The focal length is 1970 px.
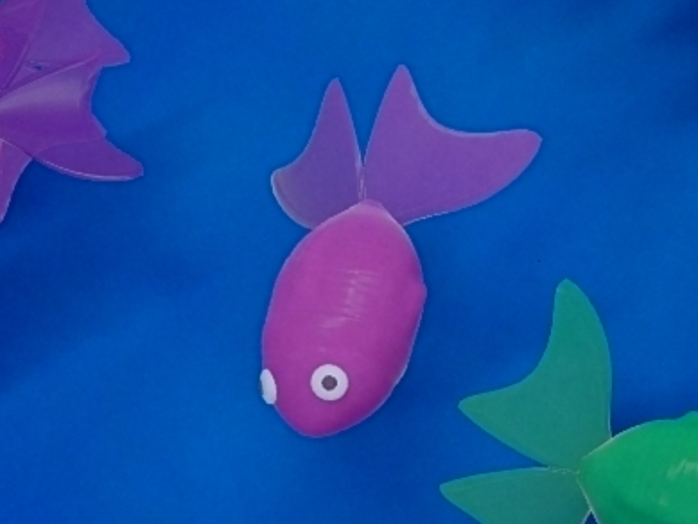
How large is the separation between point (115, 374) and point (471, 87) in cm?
5.7

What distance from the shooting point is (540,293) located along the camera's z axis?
0.23m

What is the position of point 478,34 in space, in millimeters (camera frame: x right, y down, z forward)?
(16, -28, 243)

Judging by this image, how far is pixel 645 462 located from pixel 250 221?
66 mm

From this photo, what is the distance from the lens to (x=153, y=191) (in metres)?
0.25

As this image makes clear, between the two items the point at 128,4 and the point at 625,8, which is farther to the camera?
the point at 128,4

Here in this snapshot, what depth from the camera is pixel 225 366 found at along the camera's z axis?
0.790ft

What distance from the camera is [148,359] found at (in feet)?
0.80

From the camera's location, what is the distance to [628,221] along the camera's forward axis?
0.750 feet

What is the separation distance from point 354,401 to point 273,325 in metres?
0.01

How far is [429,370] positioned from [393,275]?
32 mm

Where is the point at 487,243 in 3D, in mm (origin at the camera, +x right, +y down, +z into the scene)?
(16, -2, 234)

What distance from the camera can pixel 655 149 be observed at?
0.23m

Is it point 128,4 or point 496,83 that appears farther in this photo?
point 128,4

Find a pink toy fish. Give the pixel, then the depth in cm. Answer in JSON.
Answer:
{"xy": [322, 289], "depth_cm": 20.1}

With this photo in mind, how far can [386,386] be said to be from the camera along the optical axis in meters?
0.20

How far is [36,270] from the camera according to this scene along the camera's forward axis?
0.835ft

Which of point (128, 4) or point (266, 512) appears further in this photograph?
point (128, 4)
